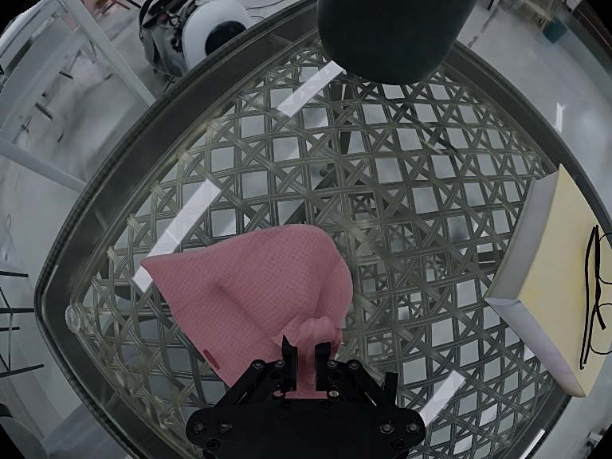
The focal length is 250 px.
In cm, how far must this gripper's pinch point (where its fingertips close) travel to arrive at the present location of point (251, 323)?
3.6

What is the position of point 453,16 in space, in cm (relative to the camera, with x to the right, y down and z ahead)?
(10.9, -15.7, 11.2)

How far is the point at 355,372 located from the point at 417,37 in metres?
0.22

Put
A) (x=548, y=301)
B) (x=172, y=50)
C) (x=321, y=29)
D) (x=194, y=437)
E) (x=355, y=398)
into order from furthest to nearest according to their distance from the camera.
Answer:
1. (x=172, y=50)
2. (x=321, y=29)
3. (x=548, y=301)
4. (x=355, y=398)
5. (x=194, y=437)

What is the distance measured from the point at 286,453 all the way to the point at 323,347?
0.196 feet

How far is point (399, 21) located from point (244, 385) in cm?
23.9

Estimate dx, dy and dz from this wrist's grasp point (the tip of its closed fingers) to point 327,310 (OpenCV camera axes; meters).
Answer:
(0.014, -0.011, 0.017)

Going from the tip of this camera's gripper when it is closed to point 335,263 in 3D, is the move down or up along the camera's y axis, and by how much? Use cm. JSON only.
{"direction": "up", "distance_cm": 3.8}

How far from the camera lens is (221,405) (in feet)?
0.27

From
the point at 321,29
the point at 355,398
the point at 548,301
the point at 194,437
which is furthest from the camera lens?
the point at 321,29

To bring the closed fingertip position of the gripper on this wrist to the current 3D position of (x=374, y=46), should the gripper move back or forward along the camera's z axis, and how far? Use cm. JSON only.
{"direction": "forward", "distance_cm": 2.5}

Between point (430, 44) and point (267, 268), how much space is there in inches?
8.22

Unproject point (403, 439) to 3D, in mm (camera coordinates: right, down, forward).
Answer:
(35, 75, 62)

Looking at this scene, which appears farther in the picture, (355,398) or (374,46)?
(374,46)

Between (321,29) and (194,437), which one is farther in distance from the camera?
(321,29)

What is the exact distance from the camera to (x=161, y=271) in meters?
0.14

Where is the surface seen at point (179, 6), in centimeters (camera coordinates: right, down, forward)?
(-48.0, -84.7, 59.1)

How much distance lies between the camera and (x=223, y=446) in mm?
61

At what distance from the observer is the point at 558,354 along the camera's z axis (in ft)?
0.39

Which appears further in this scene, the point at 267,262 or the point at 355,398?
the point at 267,262

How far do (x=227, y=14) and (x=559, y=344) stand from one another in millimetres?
1100

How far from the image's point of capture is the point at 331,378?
0.10m

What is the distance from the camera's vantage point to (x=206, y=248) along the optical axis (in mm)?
144

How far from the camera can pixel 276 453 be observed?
2.38 inches

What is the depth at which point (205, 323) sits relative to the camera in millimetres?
140

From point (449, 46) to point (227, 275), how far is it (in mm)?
256

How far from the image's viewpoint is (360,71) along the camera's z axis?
195 millimetres
